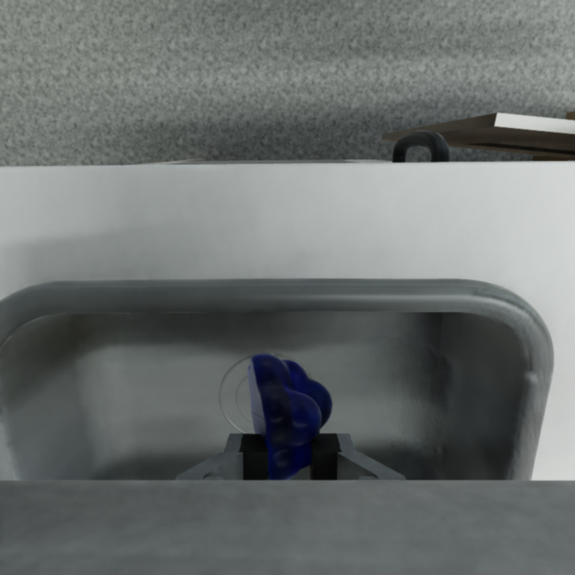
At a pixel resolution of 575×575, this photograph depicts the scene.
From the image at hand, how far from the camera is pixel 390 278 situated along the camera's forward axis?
0.548ft

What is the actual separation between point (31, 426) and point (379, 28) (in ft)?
2.621

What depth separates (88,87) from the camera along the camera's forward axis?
76.4 cm

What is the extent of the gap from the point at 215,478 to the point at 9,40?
3.006ft

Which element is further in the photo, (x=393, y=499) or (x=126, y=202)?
(x=126, y=202)

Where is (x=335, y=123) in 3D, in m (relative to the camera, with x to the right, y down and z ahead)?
(0.090, -0.304, 0.785)

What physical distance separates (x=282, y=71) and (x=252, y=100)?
73 mm

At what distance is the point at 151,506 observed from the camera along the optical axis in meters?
0.094

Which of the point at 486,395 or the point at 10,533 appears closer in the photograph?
the point at 10,533

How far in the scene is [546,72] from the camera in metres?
0.761

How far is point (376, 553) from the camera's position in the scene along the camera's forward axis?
0.080 m

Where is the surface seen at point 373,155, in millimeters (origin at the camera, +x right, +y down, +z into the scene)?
(163, -251, 803)

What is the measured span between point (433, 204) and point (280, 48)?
0.710m

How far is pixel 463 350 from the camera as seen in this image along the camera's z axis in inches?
8.75

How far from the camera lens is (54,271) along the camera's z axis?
0.165 metres

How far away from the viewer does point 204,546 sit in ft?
0.270

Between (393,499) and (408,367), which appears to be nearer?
(393,499)
